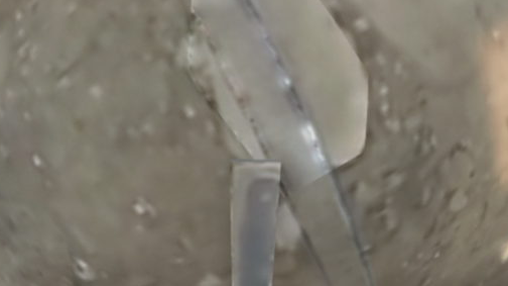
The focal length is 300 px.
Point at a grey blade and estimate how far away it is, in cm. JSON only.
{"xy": [254, 214], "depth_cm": 7.4}
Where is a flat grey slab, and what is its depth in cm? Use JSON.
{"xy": [264, 97], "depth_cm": 6.5}
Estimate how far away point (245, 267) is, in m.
0.080
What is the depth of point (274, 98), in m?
0.065
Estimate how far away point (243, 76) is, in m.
0.063
